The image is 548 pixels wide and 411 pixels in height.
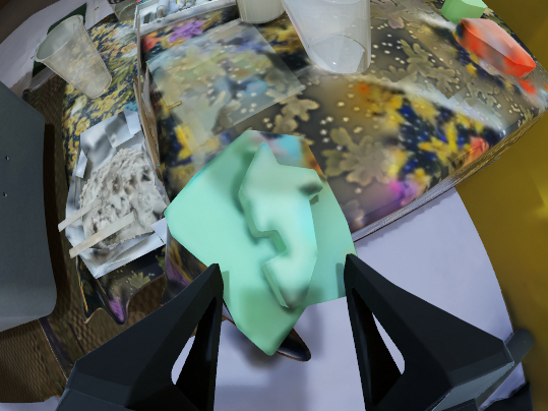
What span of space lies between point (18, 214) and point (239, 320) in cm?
50.1

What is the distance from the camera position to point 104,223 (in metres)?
0.25

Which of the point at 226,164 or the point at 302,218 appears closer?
the point at 302,218

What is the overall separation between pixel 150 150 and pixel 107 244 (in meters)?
0.14

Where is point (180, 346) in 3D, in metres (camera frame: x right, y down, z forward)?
(-0.027, 0.040, 0.066)

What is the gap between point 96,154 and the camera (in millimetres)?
288

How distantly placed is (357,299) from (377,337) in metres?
0.02

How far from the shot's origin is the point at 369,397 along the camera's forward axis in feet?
0.25

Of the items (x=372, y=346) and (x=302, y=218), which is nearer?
(x=372, y=346)

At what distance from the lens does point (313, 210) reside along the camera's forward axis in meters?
0.14

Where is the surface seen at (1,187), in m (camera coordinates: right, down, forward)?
(-0.490, -0.029, 0.303)

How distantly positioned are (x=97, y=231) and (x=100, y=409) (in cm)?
26.8

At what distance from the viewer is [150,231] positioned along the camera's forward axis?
0.836 ft

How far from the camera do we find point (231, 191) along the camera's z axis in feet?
0.48

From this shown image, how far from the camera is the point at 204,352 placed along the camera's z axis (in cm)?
9.2

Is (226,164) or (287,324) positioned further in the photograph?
(226,164)

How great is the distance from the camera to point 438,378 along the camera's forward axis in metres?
0.04
